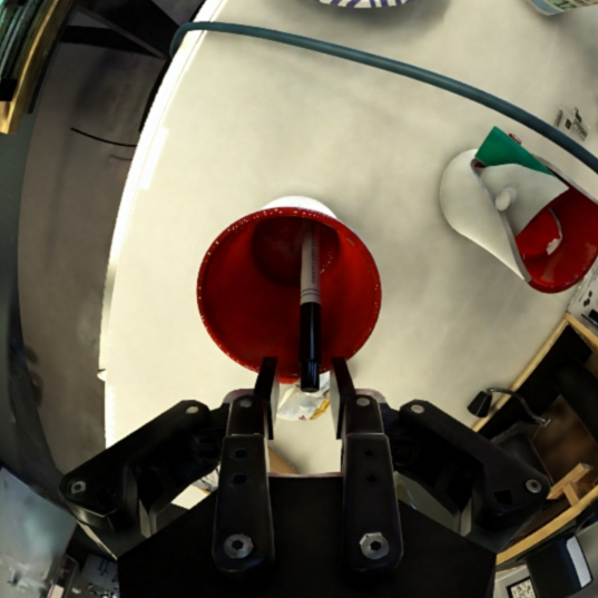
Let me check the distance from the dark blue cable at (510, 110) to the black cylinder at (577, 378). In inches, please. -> 12.9 in
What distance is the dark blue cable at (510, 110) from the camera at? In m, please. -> 0.109 m
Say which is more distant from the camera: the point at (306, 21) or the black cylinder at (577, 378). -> The black cylinder at (577, 378)
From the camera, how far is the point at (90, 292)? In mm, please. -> 1226 mm
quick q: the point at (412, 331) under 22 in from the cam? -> Yes
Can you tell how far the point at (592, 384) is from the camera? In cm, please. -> 22.0 cm
